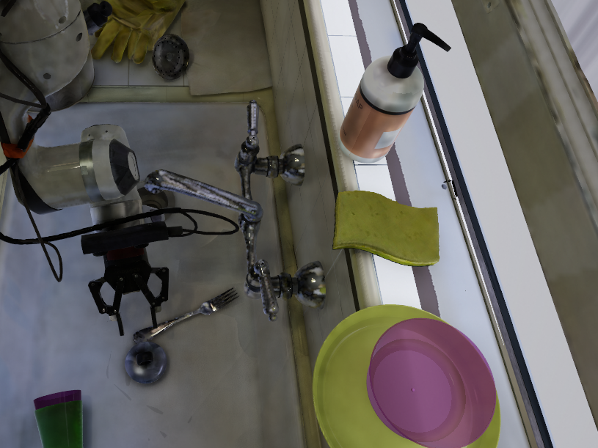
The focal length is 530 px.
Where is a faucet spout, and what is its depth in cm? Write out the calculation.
Position in the image: (222, 196)
Opposite edges: (146, 177), (263, 211)
Apparent size = √((263 - 146)² + (211 - 177)²) = 122 px
Physical size ≈ 16.8 cm
Depth = focal length × physical size / apparent size = 530 × 16.8 / 122 = 73.0 cm
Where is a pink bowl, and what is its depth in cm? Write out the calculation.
Position in the image: (417, 368)
Opposite edges: (407, 439), (457, 329)
Apparent size = √((457 - 407)² + (439 - 329)²) = 121 px
Physical size ≈ 11.6 cm
Depth = focal length × physical size / apparent size = 530 × 11.6 / 121 = 50.8 cm
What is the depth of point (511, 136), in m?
0.400
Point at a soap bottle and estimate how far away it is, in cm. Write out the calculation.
Position in the image: (365, 113)
Opposite edges: (352, 98), (405, 122)
Apparent size = √((405 - 352)² + (122 - 98)²) = 58 px
Physical size ≈ 6.5 cm
Depth = focal length × physical size / apparent size = 530 × 6.5 / 58 = 59.4 cm
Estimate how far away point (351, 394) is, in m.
0.522
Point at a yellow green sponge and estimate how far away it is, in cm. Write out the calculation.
Position in the image: (380, 215)
Opposite edges: (334, 216), (438, 239)
Apparent size = √((438 - 334)² + (239 - 216)²) = 107 px
Physical size ≈ 11.9 cm
Depth = focal length × physical size / apparent size = 530 × 11.9 / 107 = 58.9 cm
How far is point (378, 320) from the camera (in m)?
0.558
